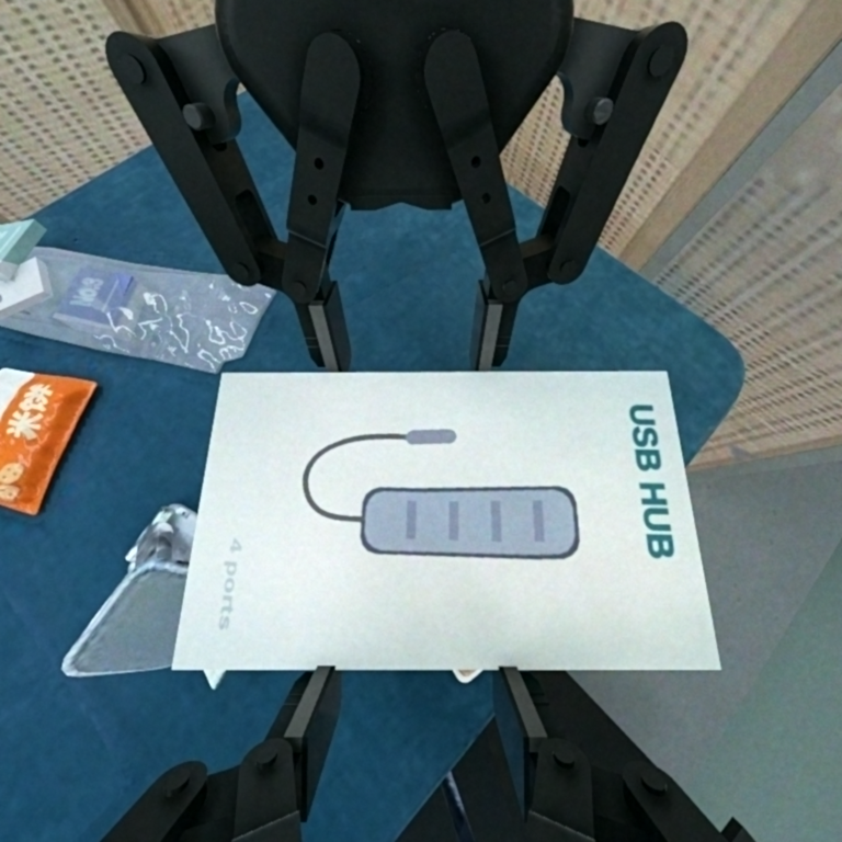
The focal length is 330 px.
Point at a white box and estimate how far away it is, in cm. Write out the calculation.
Position in the image: (341, 515)
Opposite edges: (197, 520), (693, 520)
Apparent size = 693 - 197 = 496 px
Real size ~ 19.4 cm
Depth = focal length * real size / apparent size = 330 * 19.4 / 496 = 12.9 cm
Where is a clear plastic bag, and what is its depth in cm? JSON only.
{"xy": [120, 307], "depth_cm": 32.0}
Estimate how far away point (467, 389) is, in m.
0.14
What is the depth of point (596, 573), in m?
0.13
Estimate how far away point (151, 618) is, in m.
0.19
